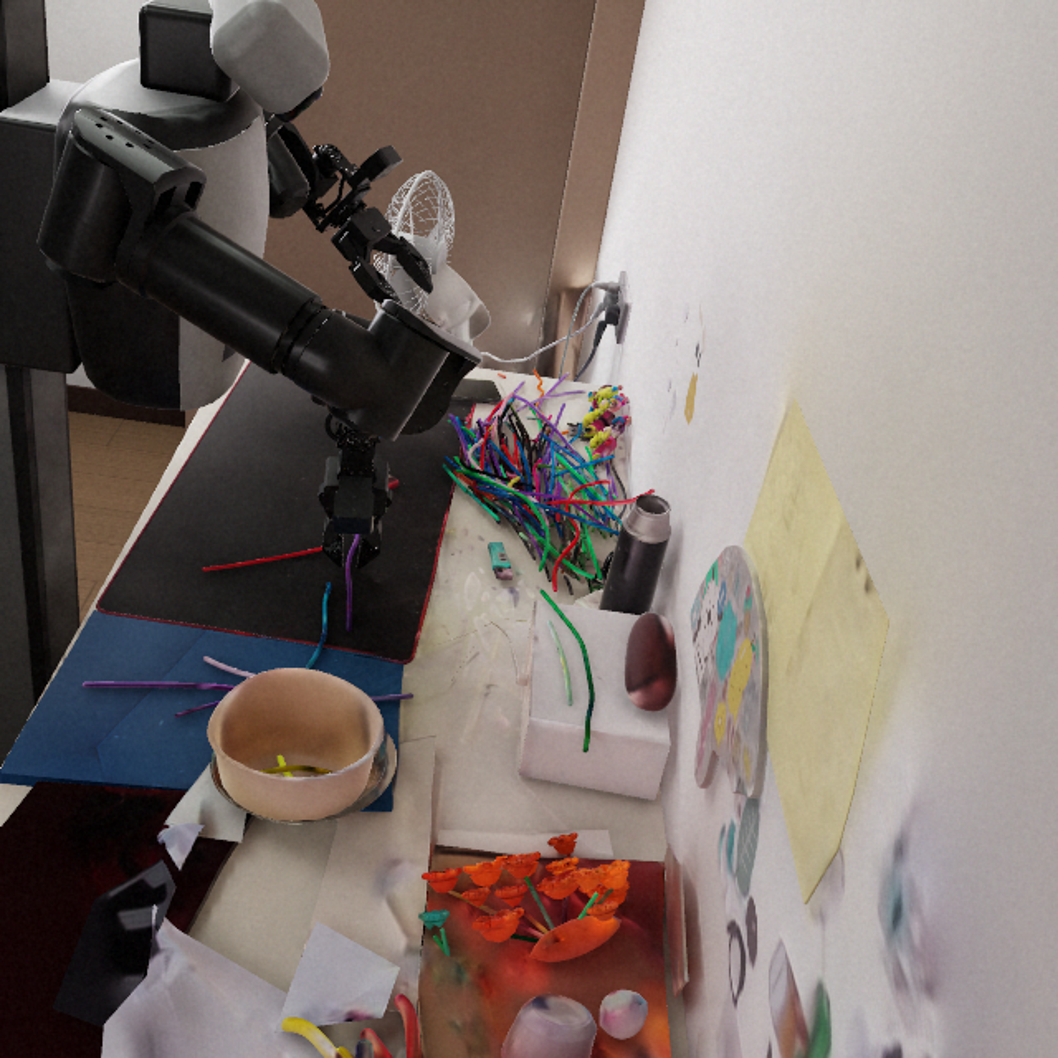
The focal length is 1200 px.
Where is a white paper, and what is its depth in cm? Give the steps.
Pixel: (351, 982)
Edge pixels: (294, 976), (384, 1008)
Apparent span = sqrt((384 - 294)^2 + (1008 - 976)^2) = 96 px
True span: about 8.7 cm
Distance = focal length * true span / apparent span = 1200 * 8.7 / 96 = 108.8 cm
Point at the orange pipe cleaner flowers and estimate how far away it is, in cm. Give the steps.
Pixel: (610, 893)
Edge pixels: (521, 854), (551, 961)
Apparent span = sqrt((551 - 521)^2 + (961 - 854)^2) = 111 px
True span: about 10.3 cm
Distance = focal length * true span / apparent span = 1200 * 10.3 / 111 = 111.4 cm
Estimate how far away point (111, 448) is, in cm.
323.4
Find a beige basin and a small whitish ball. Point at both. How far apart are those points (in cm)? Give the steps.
Beige basin: at (260, 724), depth: about 128.8 cm
Small whitish ball: at (622, 1015), depth: about 105.4 cm
Gap in the image plane: about 42.8 cm
Depth gap = 128.8 - 105.4 = 23.4 cm
Straight-line distance = sqrt(gap in the image plane^2 + depth gap^2) = sqrt(42.8^2 + 23.4^2) = 48.8 cm
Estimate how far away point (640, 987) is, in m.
1.130
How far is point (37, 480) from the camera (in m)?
1.472
